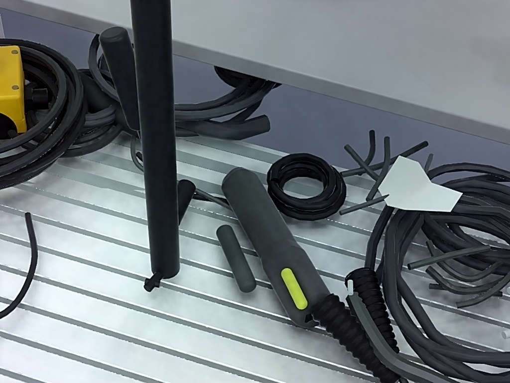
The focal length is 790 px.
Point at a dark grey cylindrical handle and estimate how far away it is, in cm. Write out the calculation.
Location: (293, 266)
Edge pixels: (259, 257), (293, 236)
Span in pixels = sqrt((293 - 259)^2 + (257 - 236)^2) = 40 px
Physical span: about 3.6 cm
Depth = focal length * physical span / span in pixels = 790 * 3.6 / 40 = 71.1 cm
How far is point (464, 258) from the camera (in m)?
0.69
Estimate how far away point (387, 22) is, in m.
0.81
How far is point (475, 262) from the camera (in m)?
0.69
